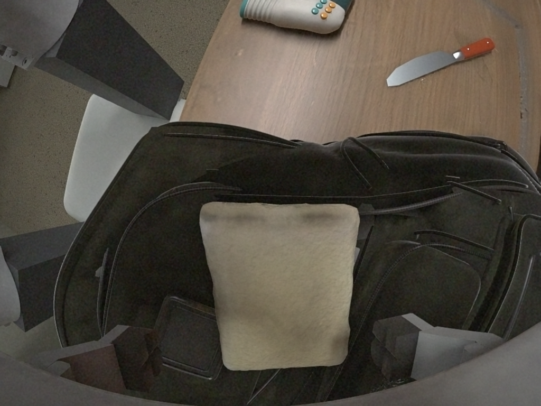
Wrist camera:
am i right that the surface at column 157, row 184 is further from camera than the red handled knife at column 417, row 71 Nope
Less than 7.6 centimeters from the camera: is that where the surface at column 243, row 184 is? Nope
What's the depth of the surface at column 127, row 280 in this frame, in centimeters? 13.4 centimeters
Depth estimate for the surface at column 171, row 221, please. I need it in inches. 5.5 inches
